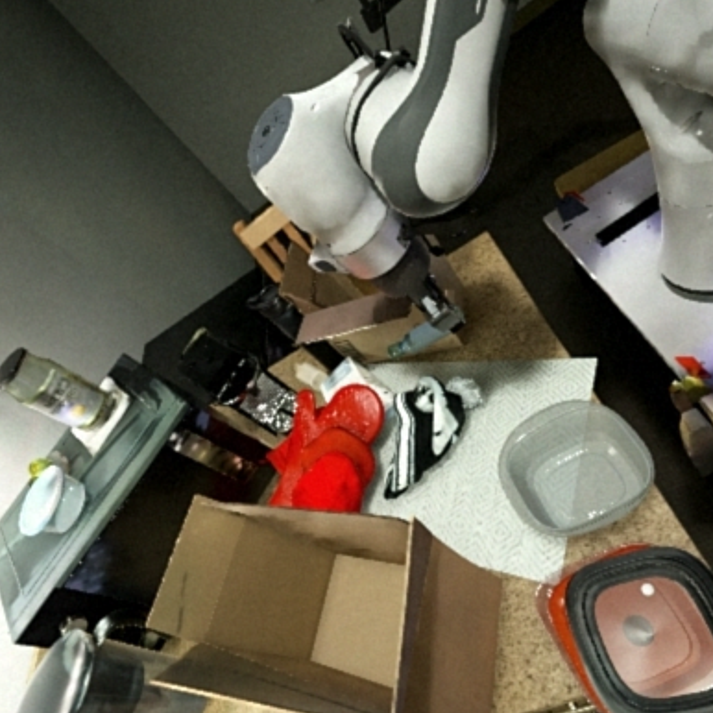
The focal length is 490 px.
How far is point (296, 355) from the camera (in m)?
1.248
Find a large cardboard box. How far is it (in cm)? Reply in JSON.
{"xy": [333, 652], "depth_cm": 79.3}
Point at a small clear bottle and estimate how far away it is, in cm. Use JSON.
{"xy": [398, 350], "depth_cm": 71.5}
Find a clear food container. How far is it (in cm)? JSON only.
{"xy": [584, 462], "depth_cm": 72.7}
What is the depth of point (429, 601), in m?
0.528
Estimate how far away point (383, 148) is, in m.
0.377
